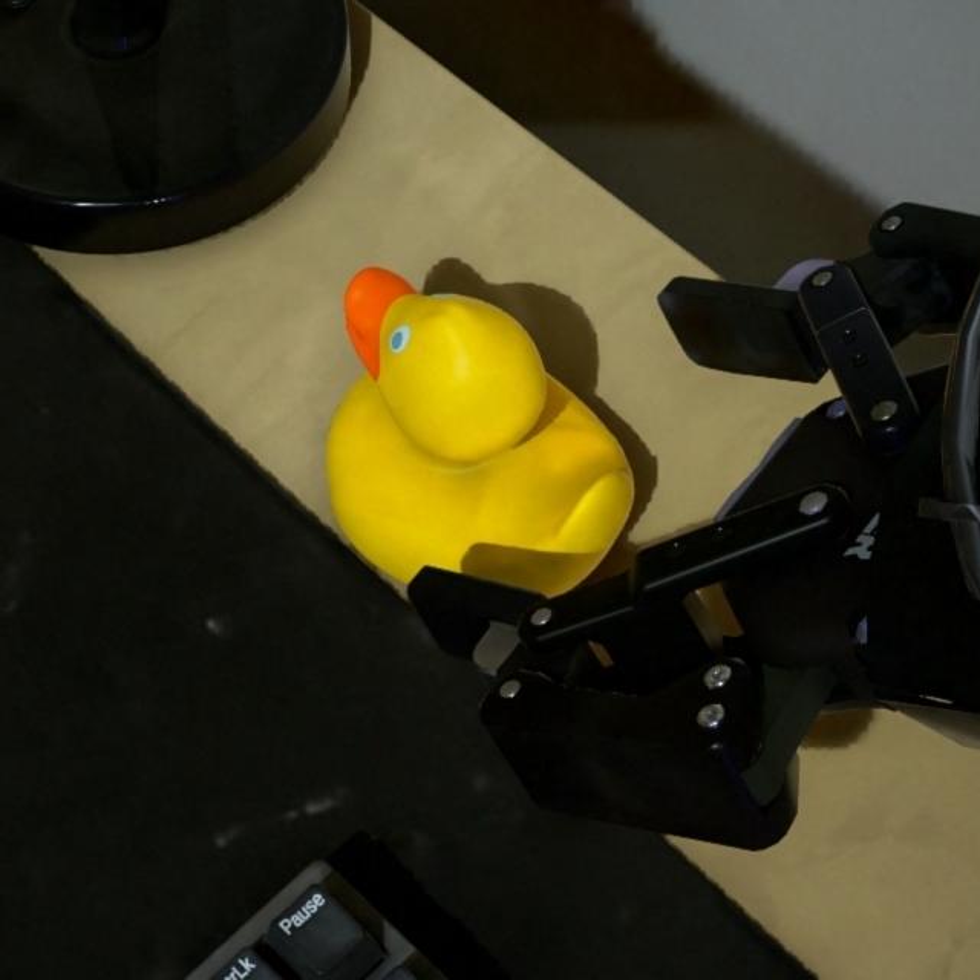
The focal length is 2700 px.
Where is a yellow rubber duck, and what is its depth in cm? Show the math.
Location: (414, 452)
Opposite edges: (332, 418), (624, 454)
Apparent size = √((624 − 332)² + (454 − 418)²) = 294 px
Real size ≈ 6.8 cm
Distance from the camera = focal length × real size / apparent size = 2700 × 6.8 / 294 = 62.4 cm
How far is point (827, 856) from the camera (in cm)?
58.5
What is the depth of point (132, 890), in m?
0.589
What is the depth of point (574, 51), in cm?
133.1
